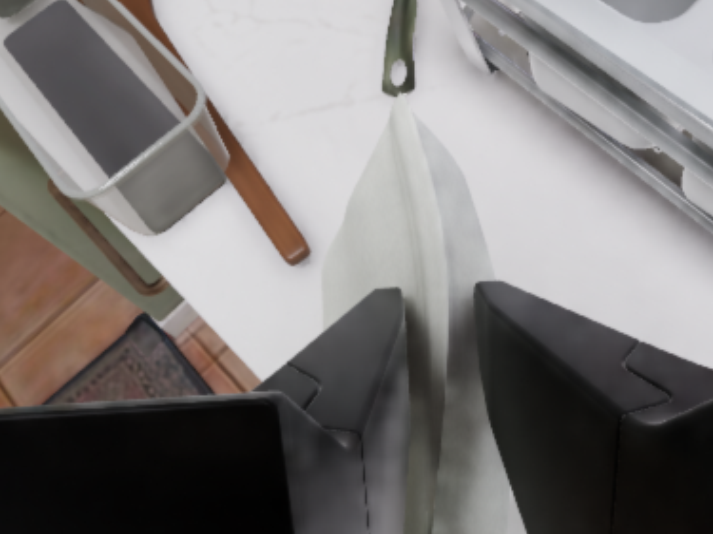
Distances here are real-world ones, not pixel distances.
| the spot at [400, 457] / the spot at [65, 61] distance | 0.44 m. |
| camera depth of the spot at [305, 379] | 0.07 m. |
| distance from camera to the spot at [65, 61] | 0.45 m. |
| estimated 3D distance, the spot at [305, 379] to the spot at [417, 244] | 0.04 m. |
